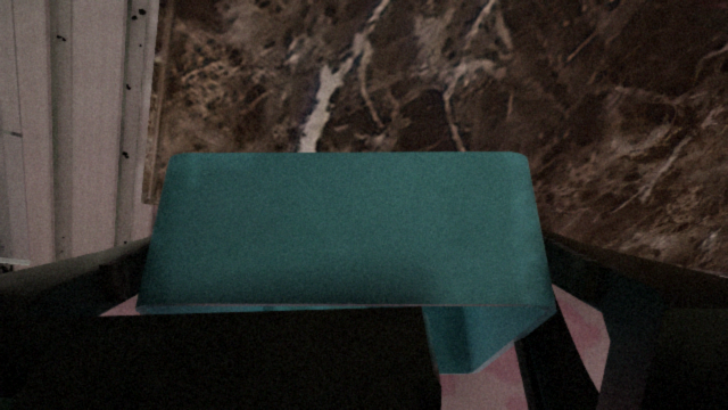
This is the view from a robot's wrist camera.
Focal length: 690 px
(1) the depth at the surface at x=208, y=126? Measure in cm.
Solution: 32.4 cm
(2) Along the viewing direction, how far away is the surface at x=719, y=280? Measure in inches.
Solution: 3.9 in
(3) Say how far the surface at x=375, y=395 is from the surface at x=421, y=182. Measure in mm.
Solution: 58 mm
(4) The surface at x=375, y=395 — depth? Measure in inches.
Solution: 2.9 in
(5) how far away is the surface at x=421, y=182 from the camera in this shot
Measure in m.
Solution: 0.125 m
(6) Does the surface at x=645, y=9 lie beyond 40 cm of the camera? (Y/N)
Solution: N
